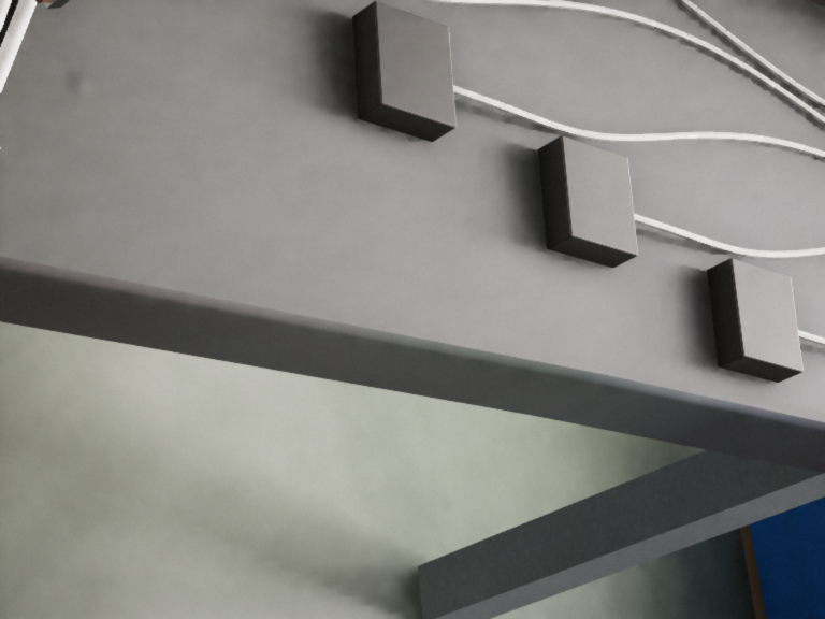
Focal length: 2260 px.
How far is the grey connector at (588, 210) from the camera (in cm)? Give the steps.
Physical span ≈ 3.2 cm
Edges: (582, 143), (593, 262)
Span in pixels = √((593 − 582)² + (262 − 143)²) = 120 px
Depth = focal length × physical span / span in pixels = 2260 × 3.2 / 120 = 60.3 cm
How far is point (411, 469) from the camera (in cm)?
159.3
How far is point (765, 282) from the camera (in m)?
0.630
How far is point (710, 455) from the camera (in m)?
1.363
